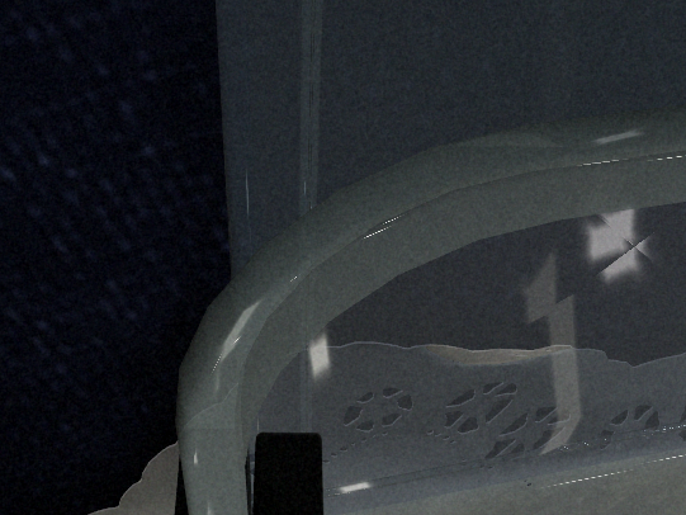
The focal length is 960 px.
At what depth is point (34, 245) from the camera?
0.123 meters

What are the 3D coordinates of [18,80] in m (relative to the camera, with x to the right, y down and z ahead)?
(-0.037, -0.020, 0.108)

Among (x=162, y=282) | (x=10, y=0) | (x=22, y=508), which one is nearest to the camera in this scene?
(x=10, y=0)

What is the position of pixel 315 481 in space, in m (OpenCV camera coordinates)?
(-0.003, 0.023, 0.100)

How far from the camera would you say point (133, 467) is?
0.158 meters

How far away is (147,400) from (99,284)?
0.026 meters

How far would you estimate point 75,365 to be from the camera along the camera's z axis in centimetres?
13.9

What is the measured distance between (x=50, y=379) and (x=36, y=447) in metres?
0.013

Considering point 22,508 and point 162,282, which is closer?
point 162,282

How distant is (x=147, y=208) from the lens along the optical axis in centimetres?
12.4

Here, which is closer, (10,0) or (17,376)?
(10,0)

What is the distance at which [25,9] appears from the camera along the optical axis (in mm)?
102

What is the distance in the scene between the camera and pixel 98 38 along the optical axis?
10.7cm

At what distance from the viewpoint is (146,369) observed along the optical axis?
0.143m

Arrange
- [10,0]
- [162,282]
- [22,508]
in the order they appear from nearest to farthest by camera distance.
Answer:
[10,0] < [162,282] < [22,508]

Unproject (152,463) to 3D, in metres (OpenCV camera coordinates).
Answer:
(-0.029, 0.031, 0.145)

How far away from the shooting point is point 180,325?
13.8 cm

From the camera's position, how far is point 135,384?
14.5 cm

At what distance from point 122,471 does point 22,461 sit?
17 mm

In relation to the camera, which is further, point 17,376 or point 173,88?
point 17,376

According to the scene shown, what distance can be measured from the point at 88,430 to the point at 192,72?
0.063 meters
